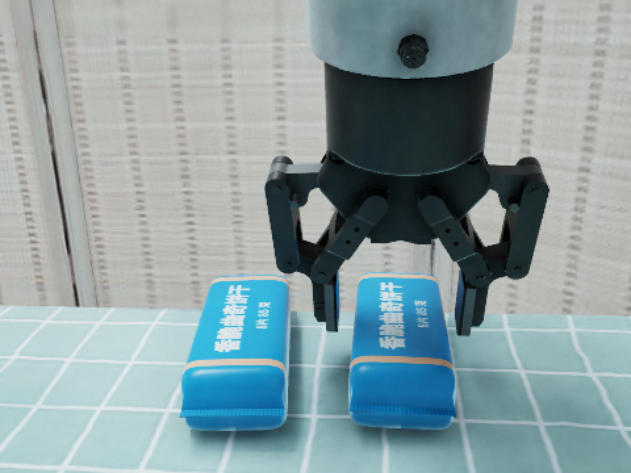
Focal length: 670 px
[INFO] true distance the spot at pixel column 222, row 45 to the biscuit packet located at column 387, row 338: 0.544 m
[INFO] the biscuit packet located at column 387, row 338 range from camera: 0.357 m
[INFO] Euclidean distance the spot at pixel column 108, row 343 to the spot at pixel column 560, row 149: 0.513 m
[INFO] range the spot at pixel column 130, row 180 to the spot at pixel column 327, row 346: 0.531 m
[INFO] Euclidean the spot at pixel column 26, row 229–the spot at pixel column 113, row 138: 0.184 m
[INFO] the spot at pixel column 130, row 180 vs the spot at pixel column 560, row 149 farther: the spot at pixel column 130, row 180
